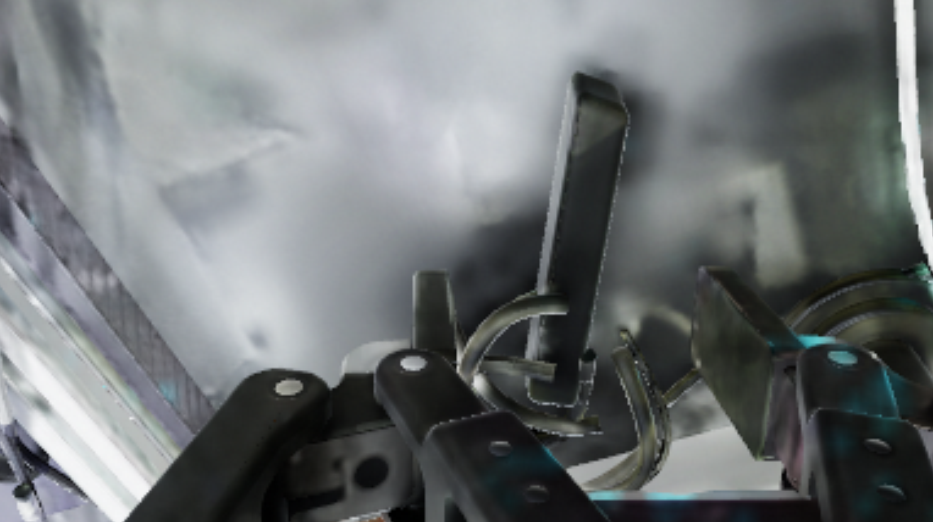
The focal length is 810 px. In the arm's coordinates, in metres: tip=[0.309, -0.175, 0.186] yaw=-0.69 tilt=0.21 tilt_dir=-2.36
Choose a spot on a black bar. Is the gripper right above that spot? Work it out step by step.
Black bar: at (592, 196)
Going straight down, the gripper lands at: (521, 101)
Gap right in the image ≈ 0.021 m
Gap up in the image ≈ -0.021 m
Image right, in the arm's axes = (cos(yaw), sin(yaw)) = (cos(-0.69), sin(-0.69)) = (0.771, -0.637)
Image up, in the arm's axes = (-sin(yaw), cos(yaw)) = (0.637, 0.771)
Move = gap right · image right + gap up · image up = 0.021 · (0.771, -0.637) + (-0.021) · (0.637, 0.771) = (0.003, -0.030) m
Goal = tip + move = (0.309, -0.175) + (0.003, -0.030) = (0.312, -0.205) m
Distance to move = √(0.003² + (-0.030)²) = 0.030 m
Lined up (within 0.02 m)? 0.030 ≥ 0.02, so no
